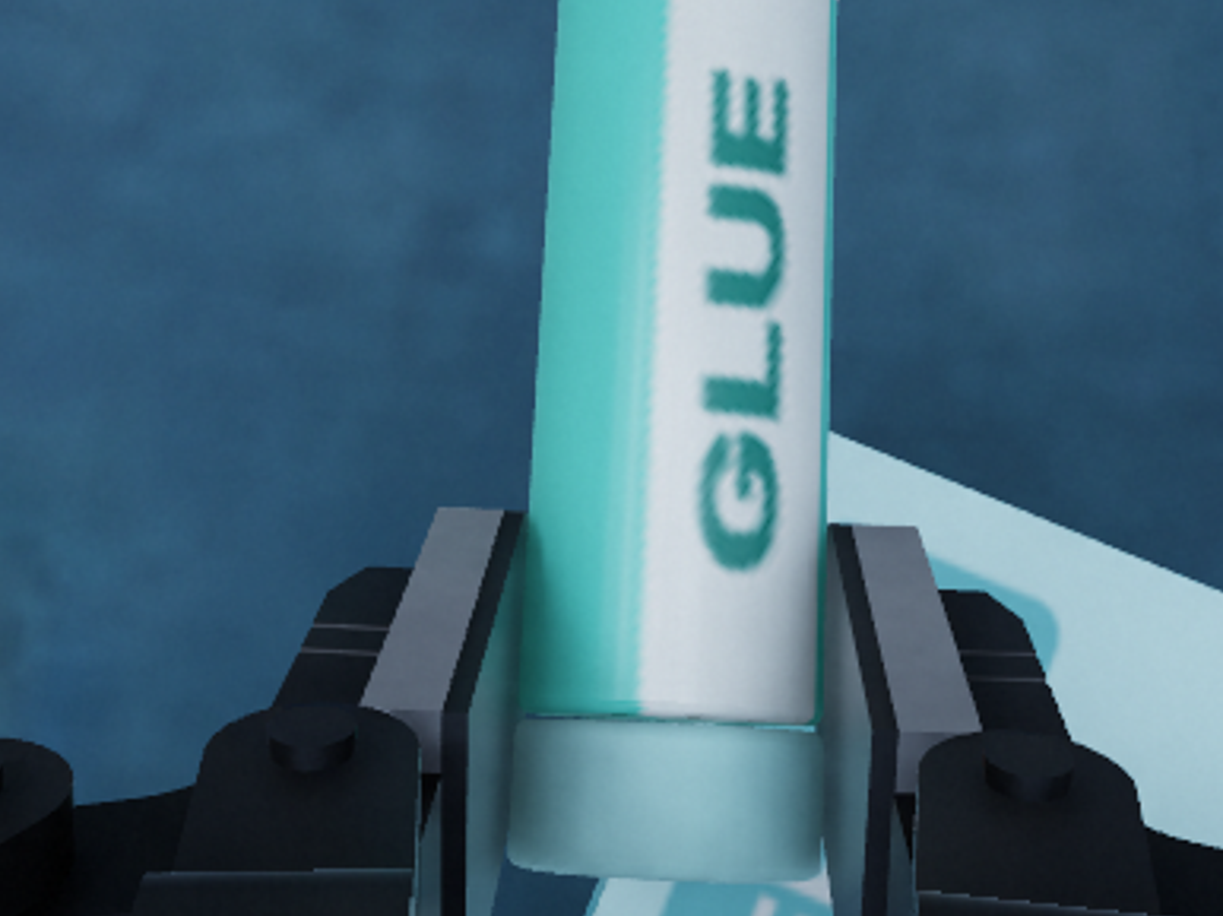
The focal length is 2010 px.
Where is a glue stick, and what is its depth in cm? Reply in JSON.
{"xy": [723, 372], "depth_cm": 14.8}
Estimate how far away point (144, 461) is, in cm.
32.9
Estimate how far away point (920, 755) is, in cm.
11.9
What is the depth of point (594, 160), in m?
0.155
